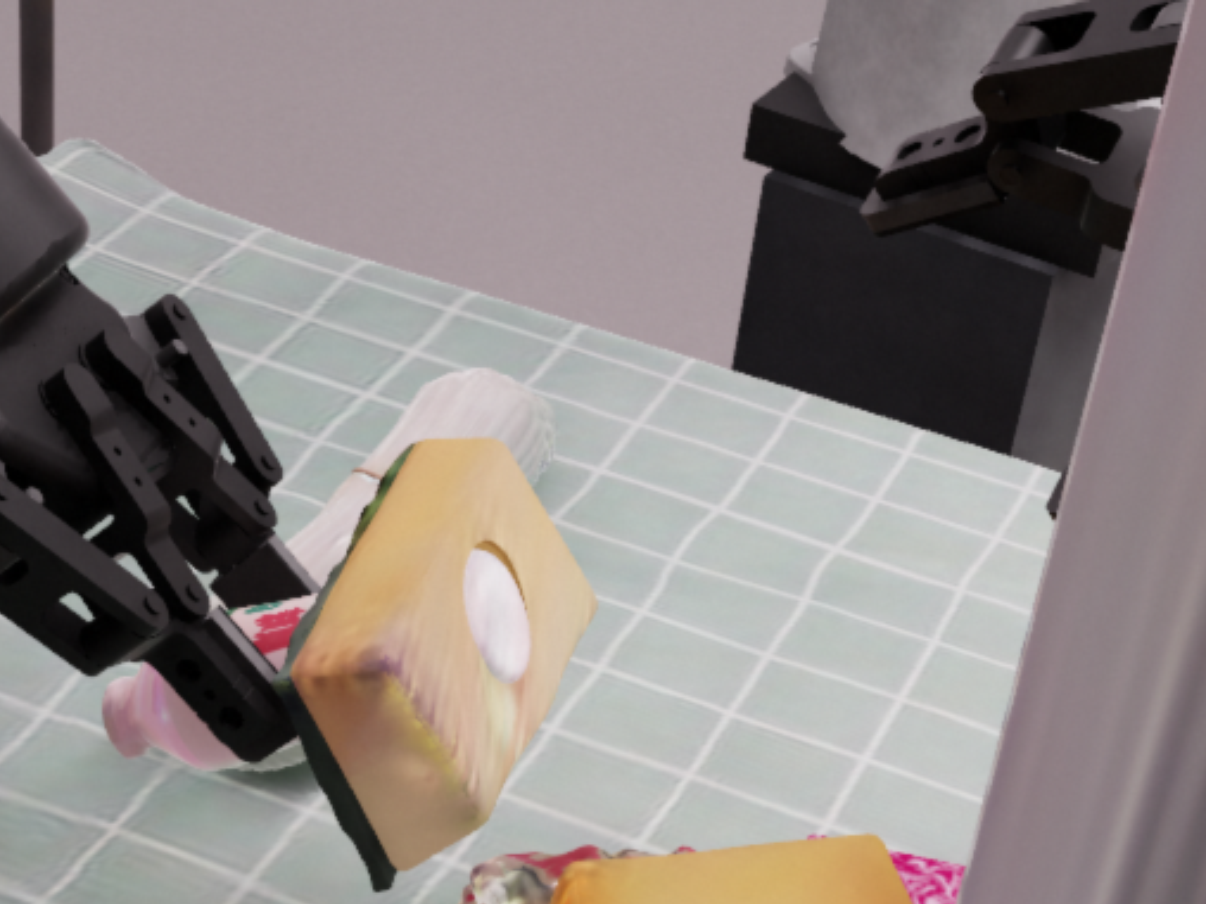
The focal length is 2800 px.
camera range to the sponge located at 357,705:
0.652 m.
the sponge located at 357,705 grasp width:
0.068 m.
